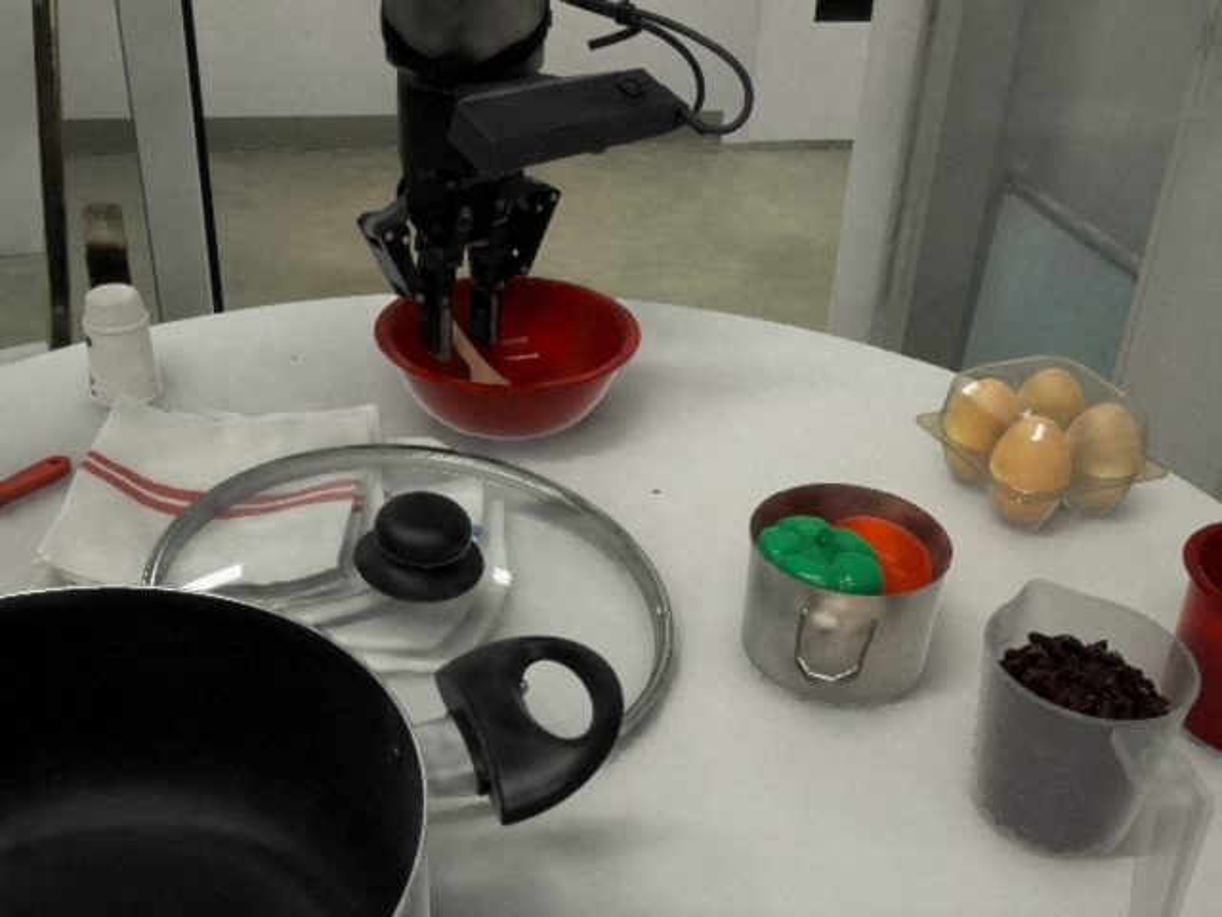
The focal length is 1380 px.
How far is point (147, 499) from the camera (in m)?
0.689
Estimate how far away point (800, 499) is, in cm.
67.7
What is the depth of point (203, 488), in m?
0.713
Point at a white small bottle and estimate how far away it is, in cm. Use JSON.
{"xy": [107, 358], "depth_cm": 82.7}
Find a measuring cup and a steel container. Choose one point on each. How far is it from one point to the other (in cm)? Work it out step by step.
Measuring cup: at (1049, 776), depth ~ 53.5 cm
Steel container: at (869, 663), depth ~ 62.2 cm
Gap in the image plane ~ 6.2 cm
Depth gap = 62.2 - 53.5 = 8.7 cm
Total distance = sqrt(gap in the image plane**2 + depth gap**2) = sqrt(6.2**2 + 8.7**2) = 10.7 cm
